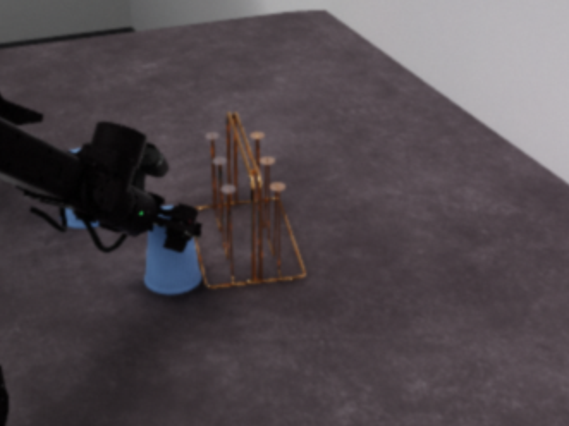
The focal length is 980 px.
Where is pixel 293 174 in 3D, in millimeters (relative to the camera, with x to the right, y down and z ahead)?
(15, -66, 1687)

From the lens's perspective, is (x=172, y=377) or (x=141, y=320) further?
(x=141, y=320)

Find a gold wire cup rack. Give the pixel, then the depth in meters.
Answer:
[217, 160], 1.423 meters

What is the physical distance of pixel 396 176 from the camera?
1684mm

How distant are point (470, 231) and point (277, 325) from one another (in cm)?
38.4

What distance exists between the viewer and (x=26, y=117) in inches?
57.46

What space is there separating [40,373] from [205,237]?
1.173ft

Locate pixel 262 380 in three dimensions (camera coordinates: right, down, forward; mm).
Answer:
(-27, 208, 1233)

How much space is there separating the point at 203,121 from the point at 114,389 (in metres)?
0.749

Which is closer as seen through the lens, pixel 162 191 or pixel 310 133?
pixel 162 191

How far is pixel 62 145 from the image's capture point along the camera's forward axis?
1.772 m

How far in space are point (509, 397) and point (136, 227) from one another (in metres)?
0.512

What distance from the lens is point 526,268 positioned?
144.2 cm

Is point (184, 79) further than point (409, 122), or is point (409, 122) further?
point (184, 79)

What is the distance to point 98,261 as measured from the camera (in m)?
1.458

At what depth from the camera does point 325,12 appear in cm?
240.6

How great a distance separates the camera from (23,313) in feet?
4.439

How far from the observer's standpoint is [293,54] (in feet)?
7.072
